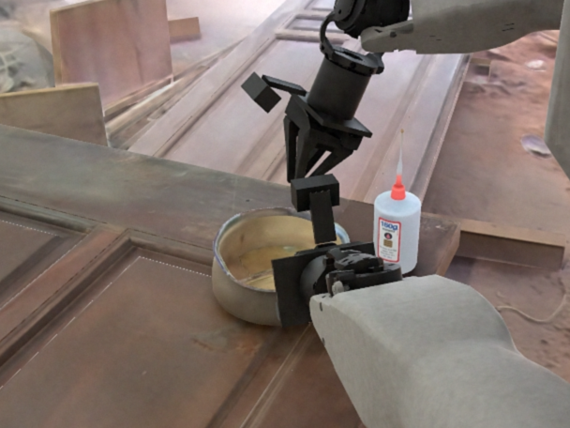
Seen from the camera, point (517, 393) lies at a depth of 0.412 metres.
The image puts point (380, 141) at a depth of 2.304 metres.
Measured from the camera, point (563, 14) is 0.356 metres away.
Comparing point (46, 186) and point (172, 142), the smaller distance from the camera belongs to point (46, 186).
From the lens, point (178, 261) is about 1.006 metres away.
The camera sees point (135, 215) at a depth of 1.078 metres.
